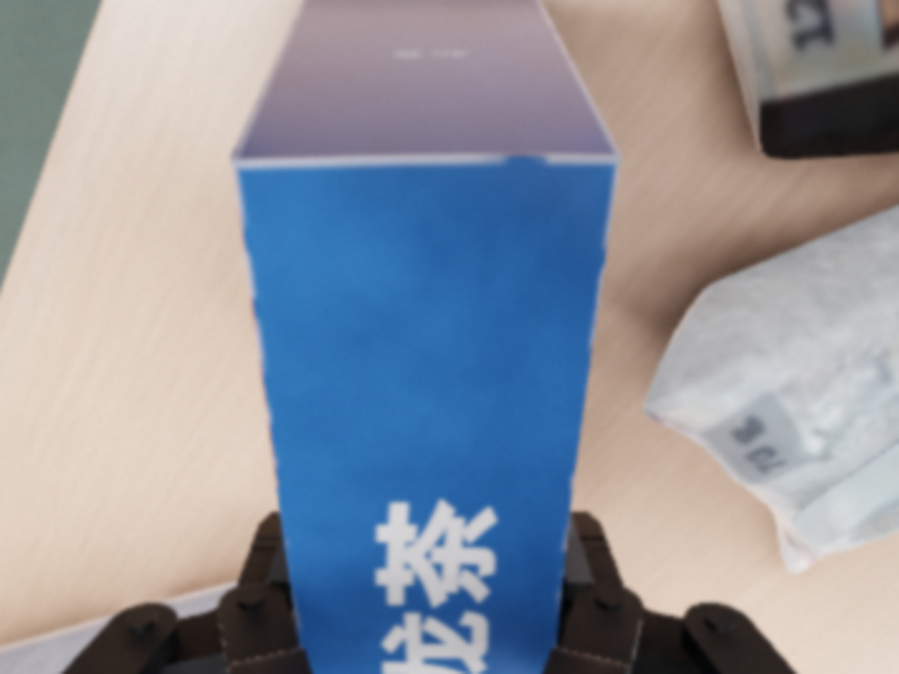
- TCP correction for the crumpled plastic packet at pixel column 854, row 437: right by 10 centimetres and up by 1 centimetre
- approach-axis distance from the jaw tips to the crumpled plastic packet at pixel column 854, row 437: 2 centimetres
